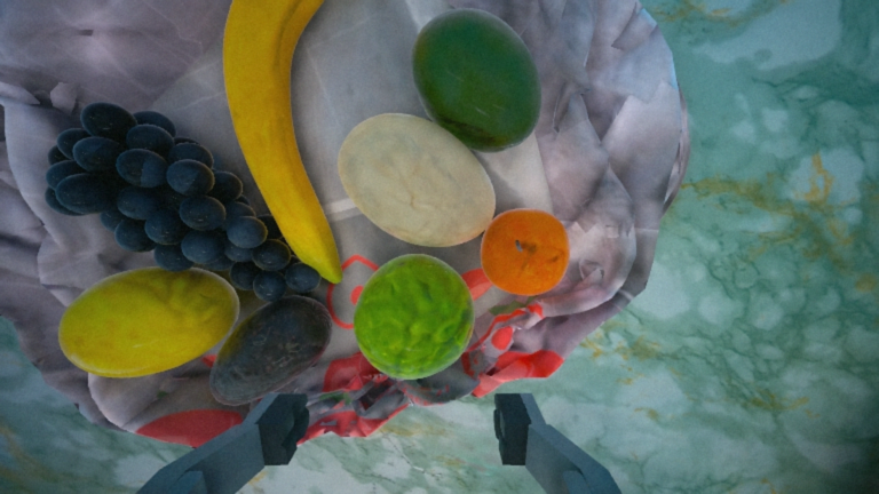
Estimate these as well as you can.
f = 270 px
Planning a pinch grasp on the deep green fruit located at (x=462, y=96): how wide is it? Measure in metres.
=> 0.054 m
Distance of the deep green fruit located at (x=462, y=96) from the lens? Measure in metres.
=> 0.118 m
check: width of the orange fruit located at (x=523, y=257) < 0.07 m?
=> Yes
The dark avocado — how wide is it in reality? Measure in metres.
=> 0.047 m
